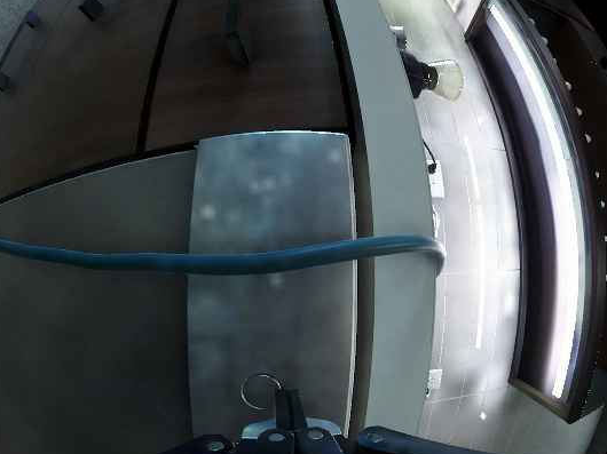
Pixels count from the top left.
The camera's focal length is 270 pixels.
| closest to end effector among the surface at (18, 208) and the surface at (18, 308) | The surface at (18, 308). |
| distance camera to the surface at (164, 89) | 7.5 inches. |
| lateral correction for the surface at (164, 89) | Left. |
| the surface at (164, 89) vert. offset from the gripper's centerline, wrist cam | Up: 8.4 inches. |
